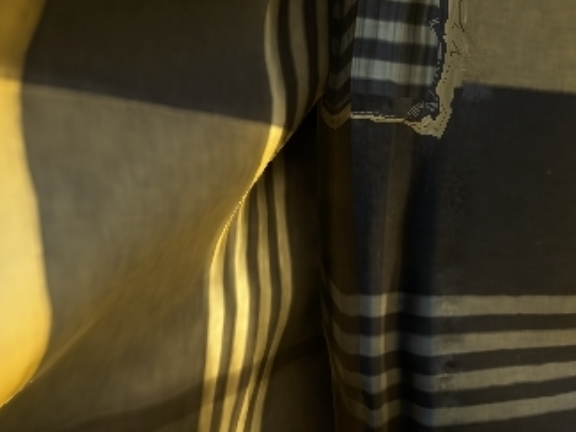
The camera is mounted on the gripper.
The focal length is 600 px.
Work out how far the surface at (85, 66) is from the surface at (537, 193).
11.6cm
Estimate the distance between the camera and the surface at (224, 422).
16.7cm
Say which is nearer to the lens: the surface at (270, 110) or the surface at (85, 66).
the surface at (85, 66)
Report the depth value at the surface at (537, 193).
16.0cm
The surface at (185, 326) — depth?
15.1cm
